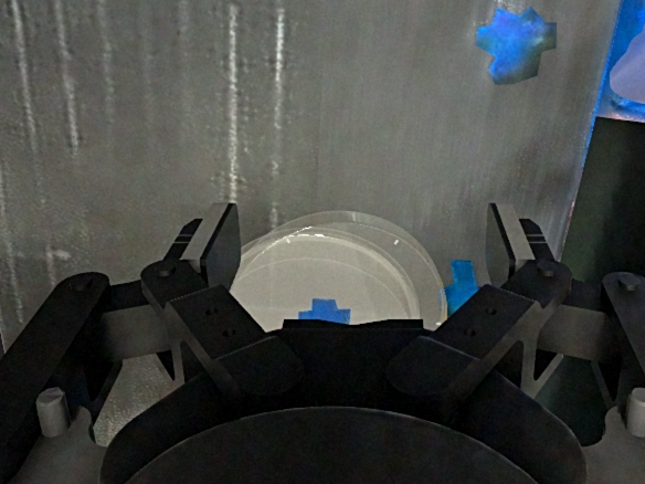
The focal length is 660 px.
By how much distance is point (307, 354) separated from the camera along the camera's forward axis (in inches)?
5.54

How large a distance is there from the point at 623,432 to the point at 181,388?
8.4 cm

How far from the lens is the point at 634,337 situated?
0.137m

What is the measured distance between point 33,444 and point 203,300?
39 mm

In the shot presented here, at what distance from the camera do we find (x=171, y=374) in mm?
168

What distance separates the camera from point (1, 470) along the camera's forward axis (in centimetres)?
12.4

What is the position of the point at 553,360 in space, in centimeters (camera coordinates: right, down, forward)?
(5.8, 2.8, 16.4)

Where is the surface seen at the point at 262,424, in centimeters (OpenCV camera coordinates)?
(-0.7, 2.2, 8.8)

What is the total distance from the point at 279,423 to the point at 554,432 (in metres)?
0.056

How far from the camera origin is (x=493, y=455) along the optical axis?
0.088 meters

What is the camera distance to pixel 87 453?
13.1 centimetres

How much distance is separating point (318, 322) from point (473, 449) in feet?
0.223

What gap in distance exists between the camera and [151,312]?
16.8cm

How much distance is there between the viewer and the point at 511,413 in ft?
0.402

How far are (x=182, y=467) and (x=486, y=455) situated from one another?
38 mm

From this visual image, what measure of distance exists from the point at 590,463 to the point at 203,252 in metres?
0.105

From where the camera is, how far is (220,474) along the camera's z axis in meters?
0.083

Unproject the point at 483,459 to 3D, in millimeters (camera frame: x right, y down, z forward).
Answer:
(21, 27, 87)
